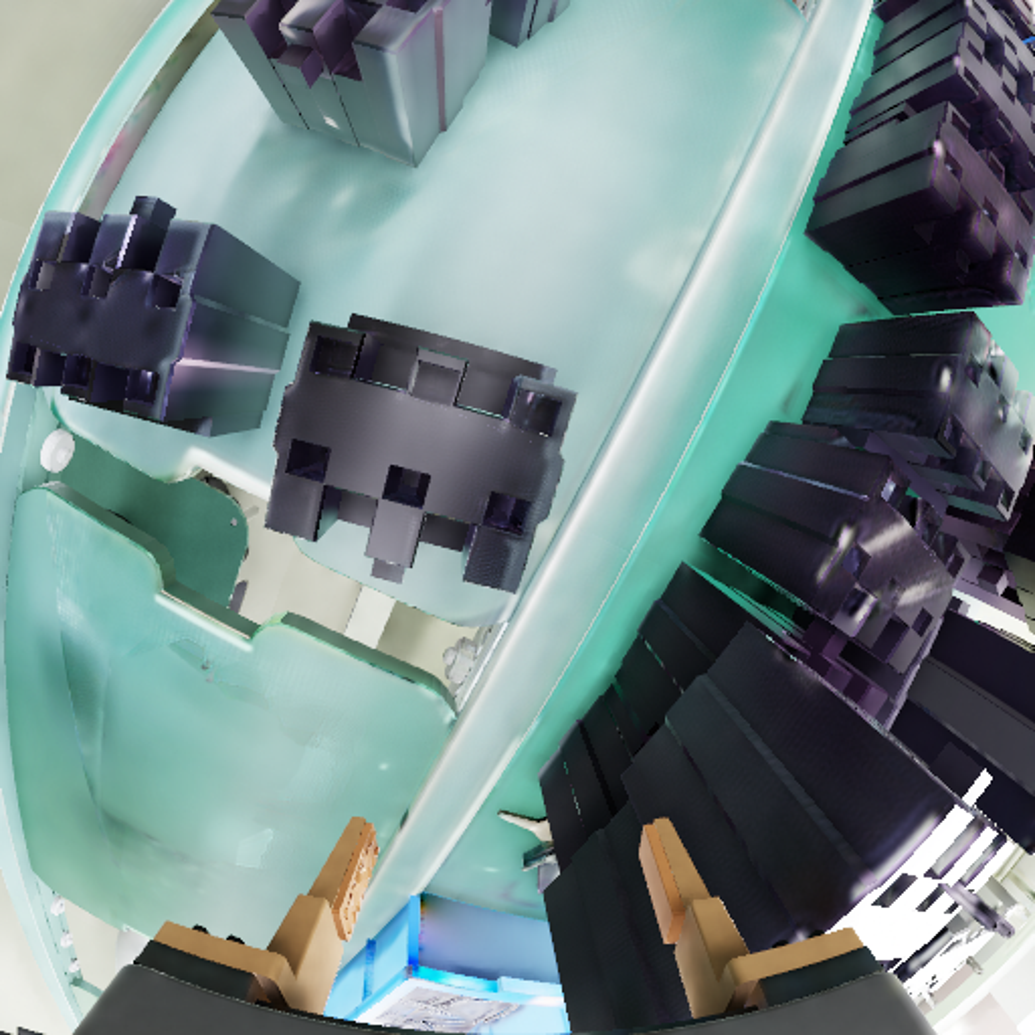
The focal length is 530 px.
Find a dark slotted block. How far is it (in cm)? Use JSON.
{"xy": [383, 401], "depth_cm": 18.4}
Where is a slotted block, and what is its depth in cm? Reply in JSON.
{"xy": [215, 330], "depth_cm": 19.2}
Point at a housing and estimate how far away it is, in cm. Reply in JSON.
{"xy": [892, 239], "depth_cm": 24.0}
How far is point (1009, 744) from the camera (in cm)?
16.1
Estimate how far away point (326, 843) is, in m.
0.38
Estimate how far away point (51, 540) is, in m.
0.29
